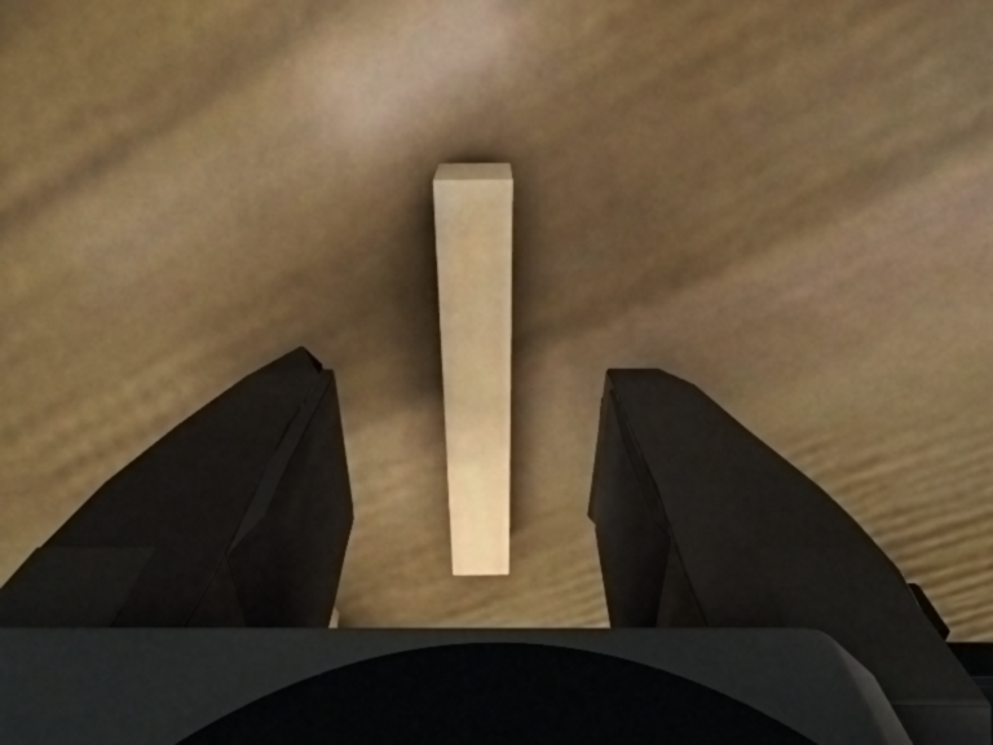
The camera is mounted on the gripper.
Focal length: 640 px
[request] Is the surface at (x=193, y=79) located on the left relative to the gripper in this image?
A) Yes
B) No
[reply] A) Yes
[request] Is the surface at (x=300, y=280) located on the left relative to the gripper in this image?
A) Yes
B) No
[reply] A) Yes
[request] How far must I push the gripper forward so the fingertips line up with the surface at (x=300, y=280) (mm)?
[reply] 19 millimeters
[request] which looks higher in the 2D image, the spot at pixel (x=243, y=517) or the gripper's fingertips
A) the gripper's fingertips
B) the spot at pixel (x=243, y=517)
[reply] A) the gripper's fingertips
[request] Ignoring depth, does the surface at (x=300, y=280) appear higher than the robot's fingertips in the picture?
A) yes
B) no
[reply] A) yes
